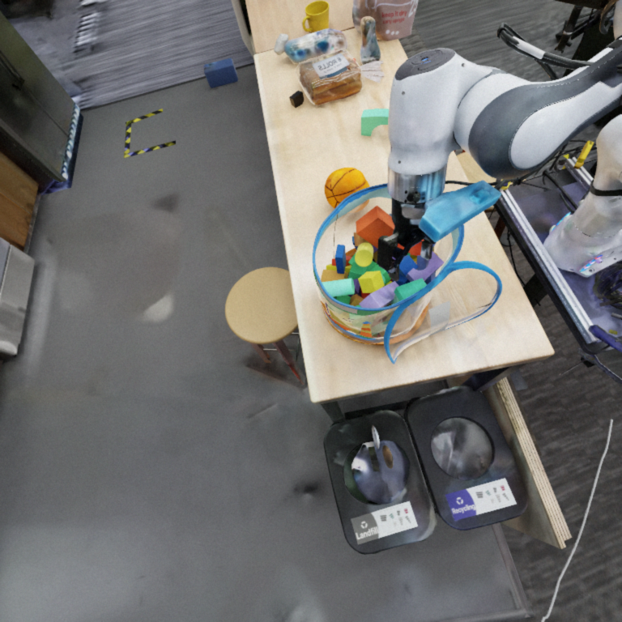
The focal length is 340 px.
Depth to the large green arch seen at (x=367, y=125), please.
1.16 m.

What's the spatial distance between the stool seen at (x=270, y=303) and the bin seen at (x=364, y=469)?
0.69 m.

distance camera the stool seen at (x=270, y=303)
1.35 m.

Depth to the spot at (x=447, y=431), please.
1.23 m.

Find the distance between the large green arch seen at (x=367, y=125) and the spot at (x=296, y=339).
1.17 m.

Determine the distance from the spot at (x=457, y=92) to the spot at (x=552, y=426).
1.70 m.

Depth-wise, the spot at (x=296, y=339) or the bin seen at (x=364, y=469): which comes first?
The bin seen at (x=364, y=469).

